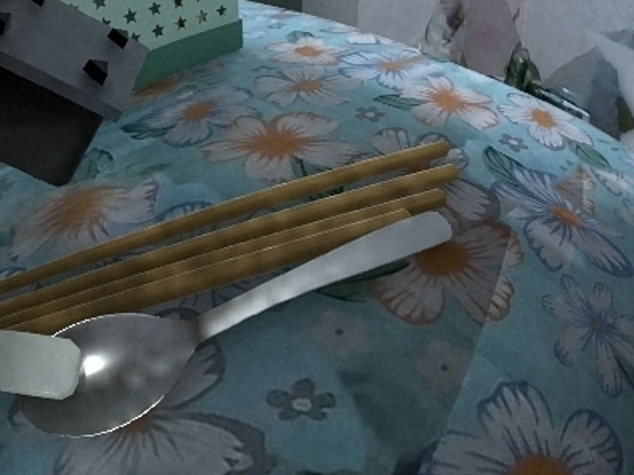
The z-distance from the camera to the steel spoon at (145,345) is 128mm.
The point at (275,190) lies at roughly 185mm from the camera.
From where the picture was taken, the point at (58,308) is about 134mm away.
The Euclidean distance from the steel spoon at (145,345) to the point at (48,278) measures 58mm.
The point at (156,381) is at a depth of 122mm.
